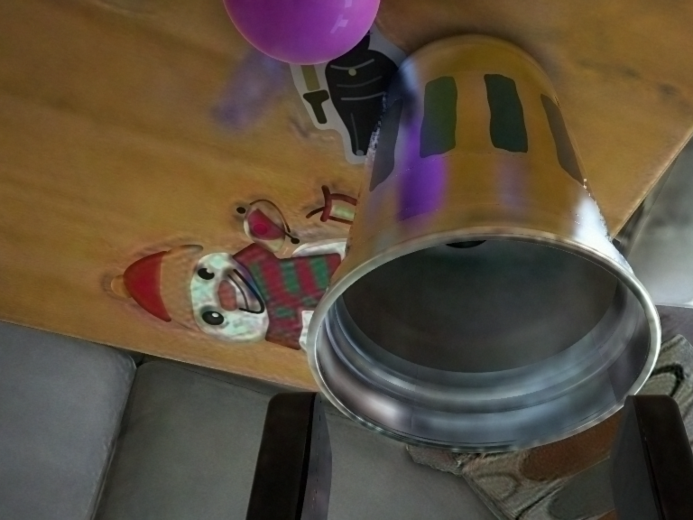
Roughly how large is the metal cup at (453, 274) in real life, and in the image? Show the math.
Physical size ≈ 11.9 cm
Endpoints: (378, 113), (533, 446)
Apparent size = sqrt((533 - 378)^2 + (446 - 113)^2) = 367 px
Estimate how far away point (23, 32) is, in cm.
26.7
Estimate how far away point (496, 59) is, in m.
0.25
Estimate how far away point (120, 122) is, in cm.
29.4
